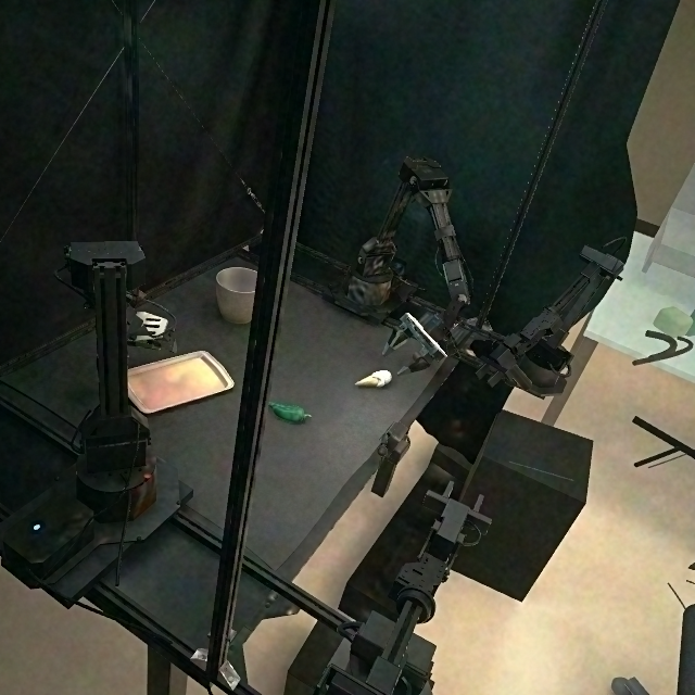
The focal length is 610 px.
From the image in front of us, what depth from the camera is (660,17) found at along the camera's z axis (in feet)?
4.249

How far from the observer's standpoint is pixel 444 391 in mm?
2024

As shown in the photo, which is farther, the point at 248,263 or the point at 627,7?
the point at 248,263

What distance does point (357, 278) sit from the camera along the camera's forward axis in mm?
1678

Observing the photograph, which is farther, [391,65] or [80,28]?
[391,65]

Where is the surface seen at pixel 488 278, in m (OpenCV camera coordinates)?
(0.404, -0.198, 1.759)

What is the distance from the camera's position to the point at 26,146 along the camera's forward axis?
3.665 feet

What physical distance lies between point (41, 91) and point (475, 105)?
1.031 meters

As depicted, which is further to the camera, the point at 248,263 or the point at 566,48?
the point at 248,263

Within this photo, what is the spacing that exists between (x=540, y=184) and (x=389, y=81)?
48.8cm

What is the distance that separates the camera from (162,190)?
1.511 metres

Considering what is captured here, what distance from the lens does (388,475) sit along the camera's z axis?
7.023ft

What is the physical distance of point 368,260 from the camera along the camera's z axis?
5.451 feet

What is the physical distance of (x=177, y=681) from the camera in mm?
1037

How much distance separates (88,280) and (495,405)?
1.409 meters

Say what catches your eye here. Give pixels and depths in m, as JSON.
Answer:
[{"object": "rectangular tray", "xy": [177, 381], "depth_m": 1.359}]

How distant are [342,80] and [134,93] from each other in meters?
0.631

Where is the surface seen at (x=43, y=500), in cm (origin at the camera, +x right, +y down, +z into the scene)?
(-50.2, 25.2, 101.3)
